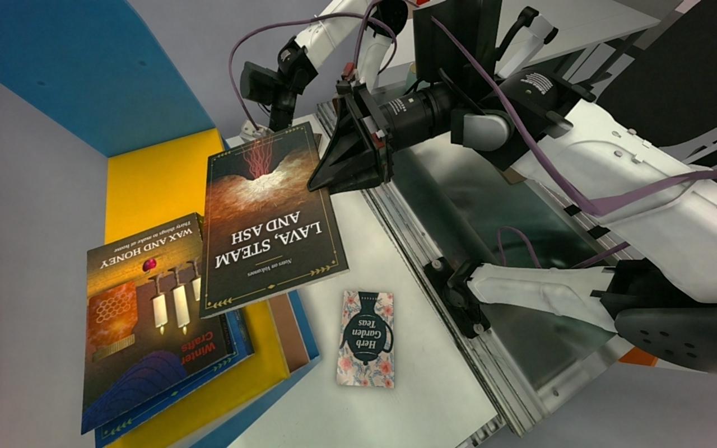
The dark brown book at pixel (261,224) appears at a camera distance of 22 cm.
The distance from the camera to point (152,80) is 34 cm.
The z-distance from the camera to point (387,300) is 54 cm.
